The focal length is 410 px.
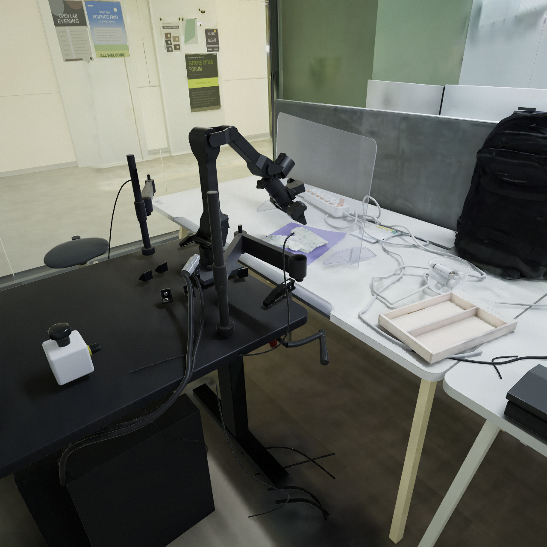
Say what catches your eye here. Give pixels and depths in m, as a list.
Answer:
- black box (541, 428): 0.731 m
- light grey cable (406, 347): 0.960 m
- wooden tray (461, 324): 1.034 m
- cloth (298, 242): 1.468 m

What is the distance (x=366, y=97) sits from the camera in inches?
106.06

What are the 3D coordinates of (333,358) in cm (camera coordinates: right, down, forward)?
(29.7, 42.2, 202.1)

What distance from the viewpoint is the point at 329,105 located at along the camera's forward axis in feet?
6.19

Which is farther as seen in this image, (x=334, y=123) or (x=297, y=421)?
(x=334, y=123)

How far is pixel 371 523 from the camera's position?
4.318 ft

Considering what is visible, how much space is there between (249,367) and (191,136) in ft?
3.99

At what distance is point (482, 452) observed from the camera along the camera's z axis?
0.97 m

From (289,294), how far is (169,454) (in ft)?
1.82

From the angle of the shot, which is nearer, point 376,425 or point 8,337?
point 8,337

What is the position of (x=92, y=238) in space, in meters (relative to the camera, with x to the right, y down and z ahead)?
(-1.011, -0.198, 2.286)

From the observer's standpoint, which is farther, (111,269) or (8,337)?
(111,269)

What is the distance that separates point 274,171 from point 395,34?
1934 mm

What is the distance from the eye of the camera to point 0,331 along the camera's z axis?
3.397ft

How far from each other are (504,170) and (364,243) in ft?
1.61

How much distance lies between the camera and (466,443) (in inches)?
61.90

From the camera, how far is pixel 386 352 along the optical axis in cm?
97.6

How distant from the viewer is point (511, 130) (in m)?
1.16
